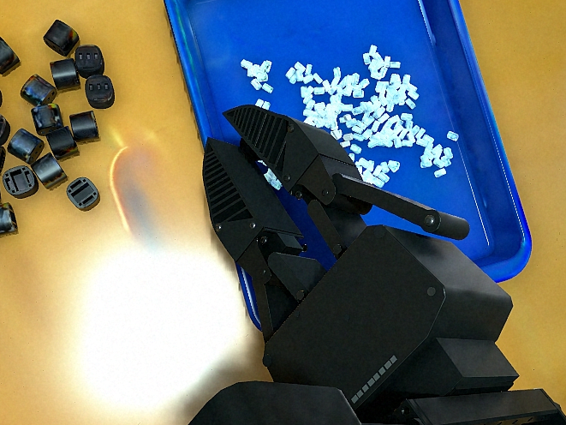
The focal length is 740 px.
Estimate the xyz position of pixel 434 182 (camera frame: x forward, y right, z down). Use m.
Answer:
(0.431, 0.089, -0.017)

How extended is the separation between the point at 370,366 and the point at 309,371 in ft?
0.09

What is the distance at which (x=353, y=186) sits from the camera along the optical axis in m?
0.29

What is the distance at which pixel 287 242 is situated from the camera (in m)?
0.33

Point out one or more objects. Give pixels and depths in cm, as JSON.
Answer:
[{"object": "black housing", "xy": [50, 174], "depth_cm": 38.8}]

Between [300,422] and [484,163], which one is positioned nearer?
[300,422]

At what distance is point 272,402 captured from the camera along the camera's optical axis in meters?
0.18

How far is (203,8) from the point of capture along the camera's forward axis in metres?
0.43

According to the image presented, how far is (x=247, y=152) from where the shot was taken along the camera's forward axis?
36.6cm

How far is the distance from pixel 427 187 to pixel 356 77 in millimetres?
76

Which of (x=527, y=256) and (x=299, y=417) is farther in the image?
(x=527, y=256)

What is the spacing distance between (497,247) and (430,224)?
0.572ft

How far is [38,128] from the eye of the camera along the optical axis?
39.2cm

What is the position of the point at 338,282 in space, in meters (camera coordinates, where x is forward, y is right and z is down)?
(0.274, 0.021, 0.026)

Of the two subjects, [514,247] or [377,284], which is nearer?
[377,284]

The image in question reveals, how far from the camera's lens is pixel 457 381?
24.2 centimetres

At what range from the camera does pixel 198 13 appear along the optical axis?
42.6cm

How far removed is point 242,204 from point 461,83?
0.545 ft
